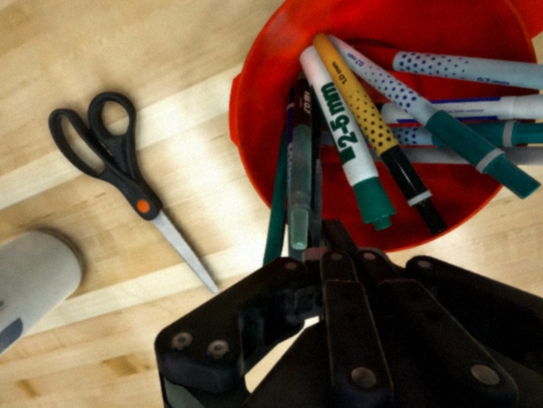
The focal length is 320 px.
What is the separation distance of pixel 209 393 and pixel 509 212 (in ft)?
0.832

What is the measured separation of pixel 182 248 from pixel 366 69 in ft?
0.641

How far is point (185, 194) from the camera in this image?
0.877ft

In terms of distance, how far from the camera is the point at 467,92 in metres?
0.186

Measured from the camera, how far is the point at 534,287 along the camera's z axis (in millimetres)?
258

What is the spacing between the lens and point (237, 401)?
0.076 meters

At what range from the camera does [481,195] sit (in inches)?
6.52

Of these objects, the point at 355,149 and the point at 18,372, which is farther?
the point at 18,372

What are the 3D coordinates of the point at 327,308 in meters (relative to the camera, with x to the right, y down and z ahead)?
(0.015, 0.029, 0.089)

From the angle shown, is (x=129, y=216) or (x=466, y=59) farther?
(x=129, y=216)

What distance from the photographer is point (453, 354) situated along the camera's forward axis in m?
0.073

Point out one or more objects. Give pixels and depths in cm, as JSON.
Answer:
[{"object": "yellow marker", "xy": [364, 106], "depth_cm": 17.9}, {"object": "writing utensil", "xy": [301, 100], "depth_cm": 19.6}, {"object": "scissors", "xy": [129, 185], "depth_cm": 25.6}, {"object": "thick white marker", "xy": [336, 107], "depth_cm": 19.0}]

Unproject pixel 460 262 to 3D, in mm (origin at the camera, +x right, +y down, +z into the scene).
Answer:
(149, 46, 258)

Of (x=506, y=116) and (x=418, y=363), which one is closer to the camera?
(x=418, y=363)

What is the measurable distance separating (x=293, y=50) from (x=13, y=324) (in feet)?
0.878

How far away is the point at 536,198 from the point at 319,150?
169mm

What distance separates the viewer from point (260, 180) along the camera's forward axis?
0.604ft

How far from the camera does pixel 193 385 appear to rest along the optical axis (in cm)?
7.9
